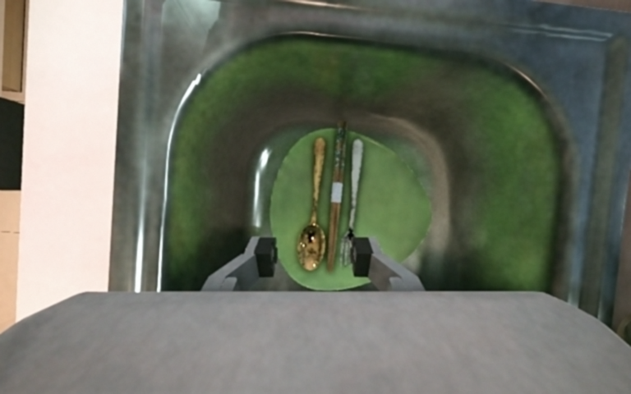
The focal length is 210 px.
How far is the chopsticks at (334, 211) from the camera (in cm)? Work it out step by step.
Actual size: about 22.0 cm
Edges: (329, 271), (343, 122)
Size in pixels = sqrt((343 - 329)^2 + (271 - 122)^2) = 150 px
Distance from the camera = focal length * actual size / size in pixels = 210 * 22.0 / 150 = 30.8 cm
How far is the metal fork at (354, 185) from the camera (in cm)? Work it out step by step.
Actual size: about 19.2 cm
Edges: (344, 266), (360, 139)
Size in pixels = sqrt((360 - 344)^2 + (266 - 139)^2) = 128 px
Distance from the camera = focal length * actual size / size in pixels = 210 * 19.2 / 128 = 31.5 cm
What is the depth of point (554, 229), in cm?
19.6
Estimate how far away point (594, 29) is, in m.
0.176
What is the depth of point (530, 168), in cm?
21.7
